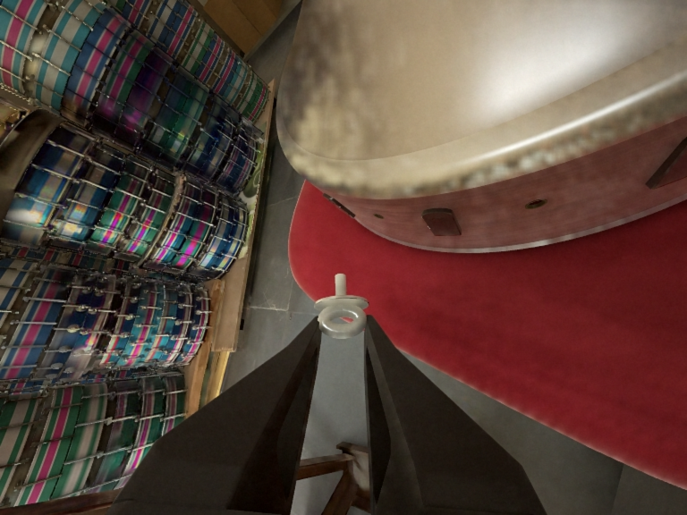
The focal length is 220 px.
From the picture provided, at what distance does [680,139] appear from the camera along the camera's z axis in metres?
0.070

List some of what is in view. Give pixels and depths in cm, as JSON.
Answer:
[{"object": "green patterned sheet", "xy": [250, 190], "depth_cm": 125.2}, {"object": "small off-white ring peg", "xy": [328, 308], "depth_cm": 10.5}]

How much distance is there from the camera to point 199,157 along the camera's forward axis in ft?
3.596

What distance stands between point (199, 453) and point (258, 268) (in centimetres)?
116.7

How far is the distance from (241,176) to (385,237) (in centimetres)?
127.4

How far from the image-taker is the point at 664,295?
107 millimetres

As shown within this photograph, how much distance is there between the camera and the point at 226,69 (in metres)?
1.284

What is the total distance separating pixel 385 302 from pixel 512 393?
10.2 centimetres

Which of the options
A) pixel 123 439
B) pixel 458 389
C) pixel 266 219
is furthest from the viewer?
pixel 266 219

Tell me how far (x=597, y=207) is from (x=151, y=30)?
177.2 centimetres

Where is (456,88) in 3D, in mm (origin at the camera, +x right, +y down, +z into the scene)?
(44, -66, 85)

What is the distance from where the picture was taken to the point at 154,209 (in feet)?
2.763

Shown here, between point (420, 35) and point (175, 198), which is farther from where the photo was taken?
point (175, 198)

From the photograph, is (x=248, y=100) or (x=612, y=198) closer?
(x=612, y=198)

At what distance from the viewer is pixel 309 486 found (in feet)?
2.103

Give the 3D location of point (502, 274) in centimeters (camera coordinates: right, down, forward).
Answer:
(10.8, 1.1, 14.9)

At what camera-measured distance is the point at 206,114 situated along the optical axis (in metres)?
1.055

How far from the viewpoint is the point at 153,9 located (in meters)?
1.037
